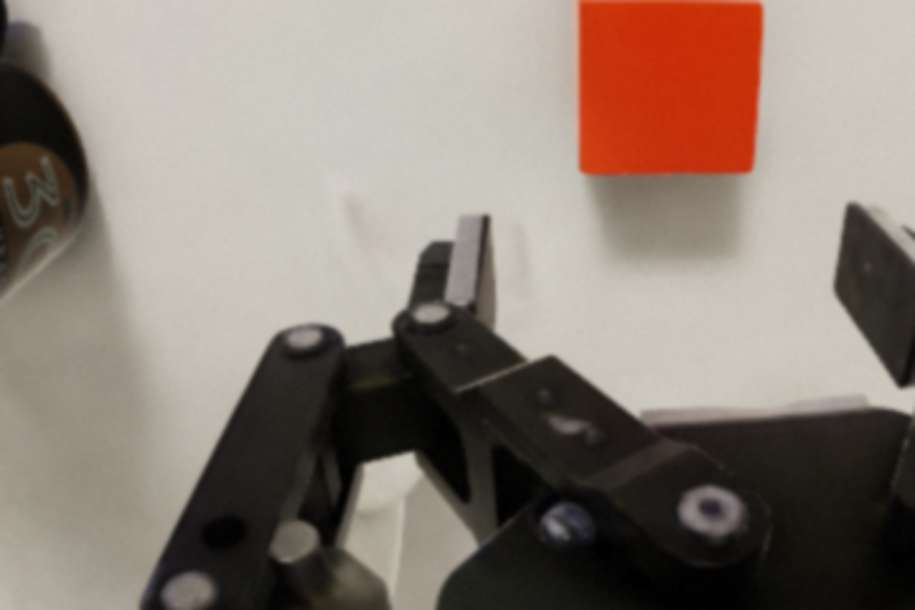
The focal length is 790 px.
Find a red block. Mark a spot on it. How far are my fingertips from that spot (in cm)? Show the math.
Where the fingertips would meet: pixel (668, 233), depth ≈ 16.6 cm
Red block: pixel (700, 64), depth ≈ 20.2 cm
Forward = object depth - fingertip depth = 20.2 - 16.6 = 3.6 cm
Right of the fingertips ≈ 1.7 cm
Down from the fingertips ≈ -4.3 cm
Total distance = √(forward² + right² + down²) = √(3.6² + 1.7² + (-4.3)²) = 5.9 cm
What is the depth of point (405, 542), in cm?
34.8
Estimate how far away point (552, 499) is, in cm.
7.9
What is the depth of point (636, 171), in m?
0.215
